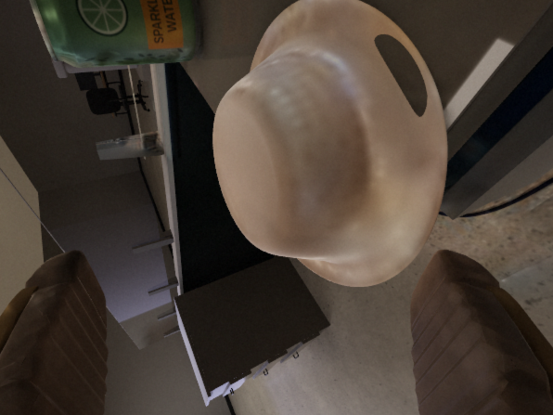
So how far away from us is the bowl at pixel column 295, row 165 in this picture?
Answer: ~4.2 in
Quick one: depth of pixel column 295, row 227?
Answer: ~4.7 in
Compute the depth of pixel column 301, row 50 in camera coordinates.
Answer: ~4.9 in
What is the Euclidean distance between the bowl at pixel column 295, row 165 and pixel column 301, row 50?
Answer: ~2.1 in
